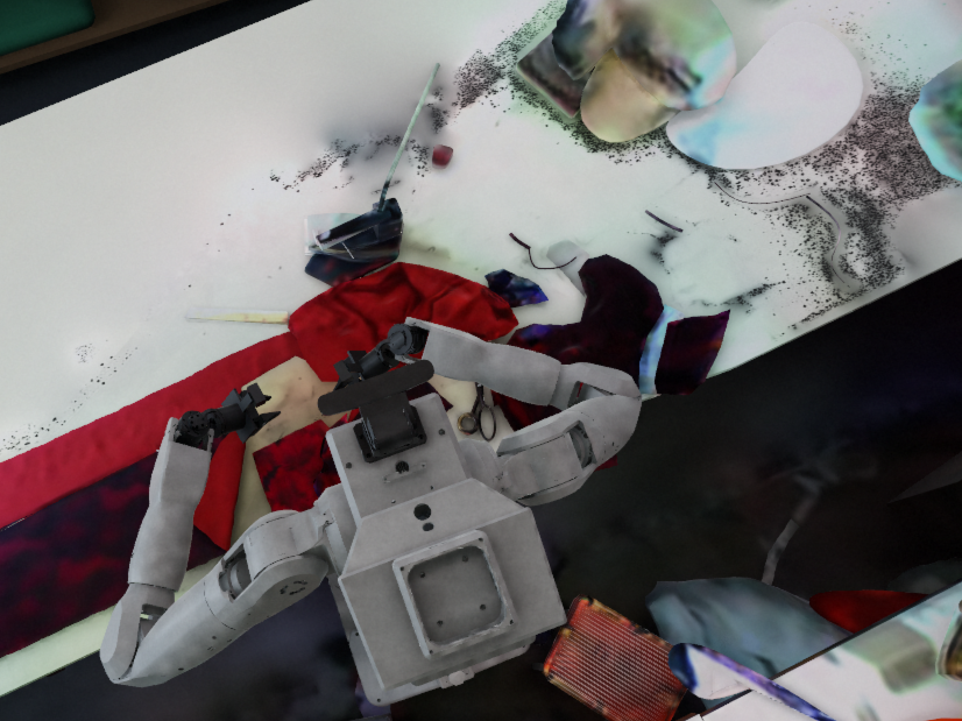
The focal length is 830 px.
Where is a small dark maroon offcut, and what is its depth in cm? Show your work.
Position in the image: (701, 341)
Endpoints: (680, 394), (699, 315)
Apparent size = √((699 − 680)² + (394 − 315)²) = 81 px
Real size ≈ 20.2 cm
Depth = focal length × real size / apparent size = 830 × 20.2 / 81 = 207.0 cm
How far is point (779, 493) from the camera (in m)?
2.728
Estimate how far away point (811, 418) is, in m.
2.804
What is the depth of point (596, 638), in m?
2.183
